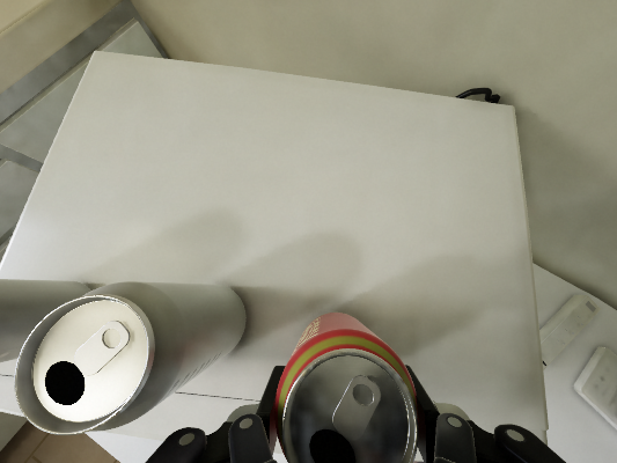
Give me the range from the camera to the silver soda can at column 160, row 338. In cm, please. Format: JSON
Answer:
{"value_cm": 11.2}
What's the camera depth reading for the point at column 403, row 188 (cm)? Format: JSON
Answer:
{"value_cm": 24.4}
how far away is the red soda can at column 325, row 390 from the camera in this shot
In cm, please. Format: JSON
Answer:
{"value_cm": 9.6}
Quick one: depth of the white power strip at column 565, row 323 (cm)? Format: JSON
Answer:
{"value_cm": 44.7}
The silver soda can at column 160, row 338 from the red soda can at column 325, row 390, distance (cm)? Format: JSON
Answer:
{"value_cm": 7.9}
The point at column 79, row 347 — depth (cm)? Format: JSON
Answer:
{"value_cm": 11.1}
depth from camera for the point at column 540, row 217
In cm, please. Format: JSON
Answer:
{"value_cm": 39.9}
